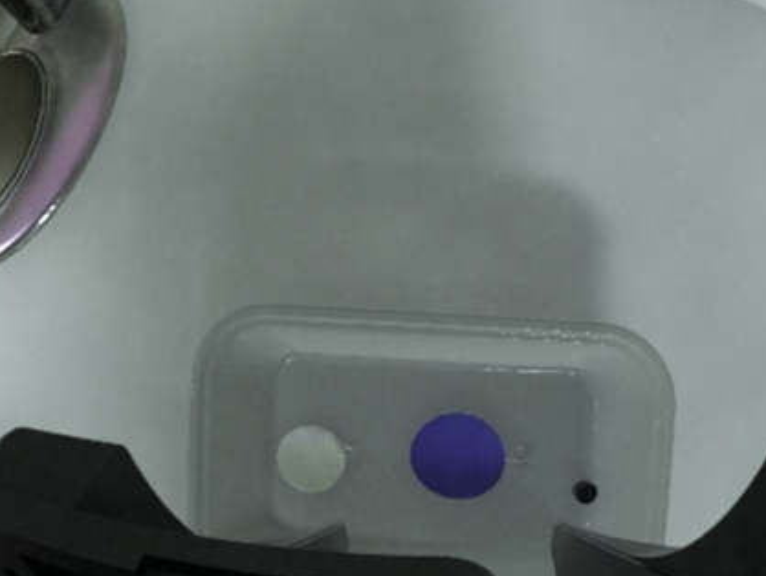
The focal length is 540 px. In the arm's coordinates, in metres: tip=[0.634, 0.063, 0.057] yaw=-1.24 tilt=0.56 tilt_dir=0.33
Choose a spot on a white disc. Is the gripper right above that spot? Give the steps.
White disc: pixel (297, 455)
Where the gripper would land: (449, 489)
Gap right in the image: about -0.065 m
Gap up in the image: about 0.012 m
Image right, in the arm's axes = (cos(yaw), sin(yaw)) = (cos(-1.24), sin(-1.24)) = (0.325, -0.946)
Image up, in the arm's axes = (-sin(yaw), cos(yaw)) = (0.946, 0.325)
Move = gap right * image right + gap up * image up = -0.065 * (0.325, -0.946) + 0.012 * (0.946, 0.325) = (-0.010, 0.065) m
New position = tip + move = (0.634, 0.063) + (-0.010, 0.065) = (0.624, 0.128) m
Length of the move = sqrt((-0.010)^2 + 0.065^2) = 0.066 m
Lined up (within 0.02 m)? 0.066 >= 0.02, so no
